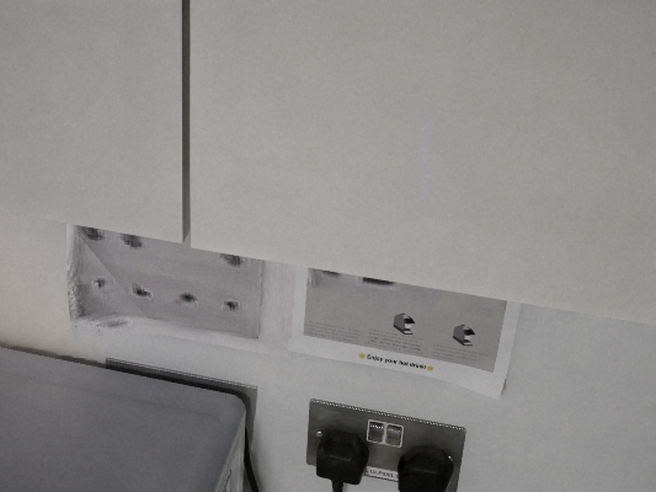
| front-most of the socket located at column 347, row 422, the spot at column 337, row 134 | The spot at column 337, row 134 |
| the spot at column 568, row 25 distance from lens | 0.69 metres |
| line length the socket located at column 347, row 422 to the spot at column 324, row 241 | 0.52 metres |
| closest between the spot at column 294, row 429 and the spot at column 142, row 26 | The spot at column 142, row 26 |
| the spot at column 195, row 331 camera range | 1.27 metres |
| the spot at column 185, row 306 observed depth | 1.25 metres |
| the spot at column 324, row 241 camera range | 0.80 metres |
